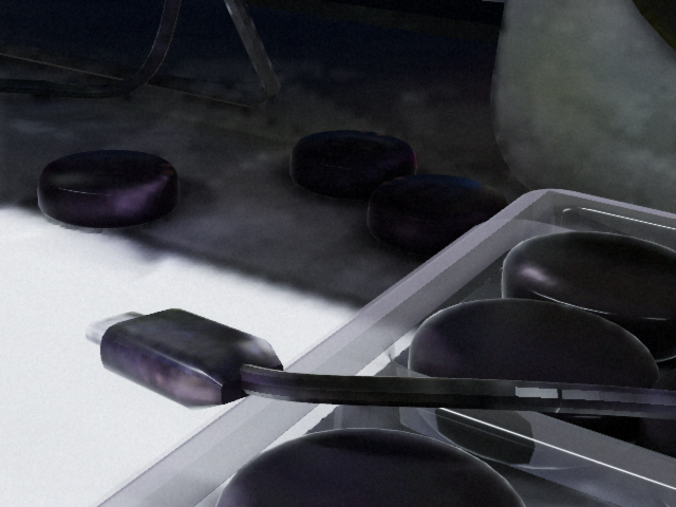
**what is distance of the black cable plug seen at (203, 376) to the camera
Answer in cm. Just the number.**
11.2

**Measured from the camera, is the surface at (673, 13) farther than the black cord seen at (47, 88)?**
no

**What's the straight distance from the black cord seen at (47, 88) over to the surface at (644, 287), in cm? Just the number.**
22.1

